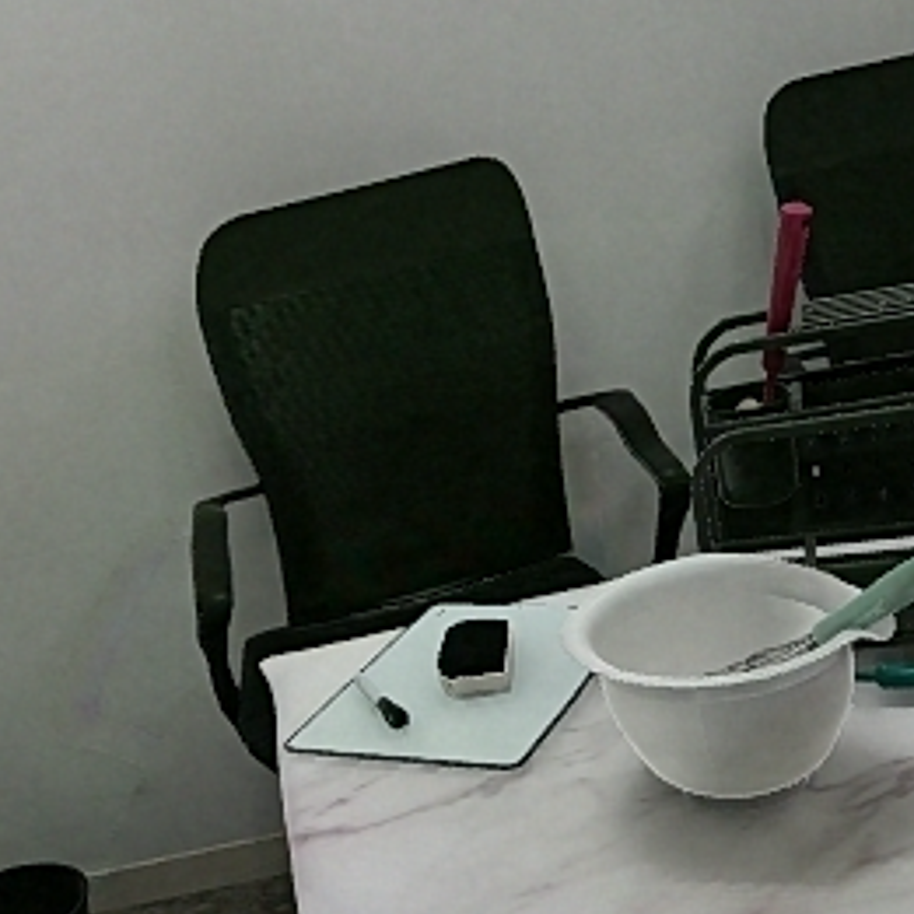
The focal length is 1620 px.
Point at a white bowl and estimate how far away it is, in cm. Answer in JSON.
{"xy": [786, 726], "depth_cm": 108.2}
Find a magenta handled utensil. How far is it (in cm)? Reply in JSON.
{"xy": [796, 225], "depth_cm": 127.9}
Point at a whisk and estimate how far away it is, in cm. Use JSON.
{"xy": [866, 607], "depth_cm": 107.3}
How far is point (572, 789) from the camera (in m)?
1.222
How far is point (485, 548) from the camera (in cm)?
229.4
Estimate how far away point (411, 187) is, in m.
2.252
